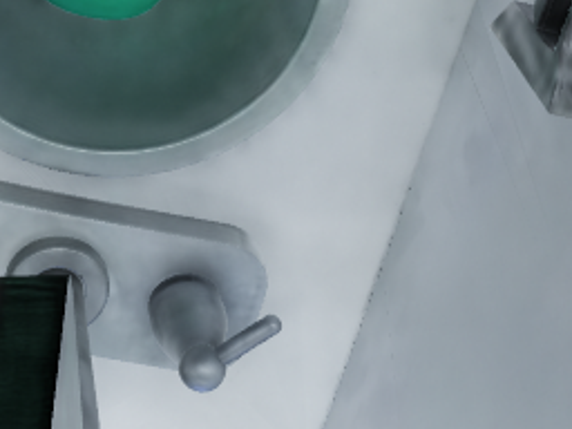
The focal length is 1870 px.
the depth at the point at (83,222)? approx. 680 mm
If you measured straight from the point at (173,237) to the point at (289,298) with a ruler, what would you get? approx. 62 mm
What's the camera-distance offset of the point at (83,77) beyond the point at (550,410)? approx. 152 mm
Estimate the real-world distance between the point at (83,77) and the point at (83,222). approx. 62 mm
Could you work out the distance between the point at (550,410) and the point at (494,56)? approx. 149 mm
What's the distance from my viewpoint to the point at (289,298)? approx. 727 mm
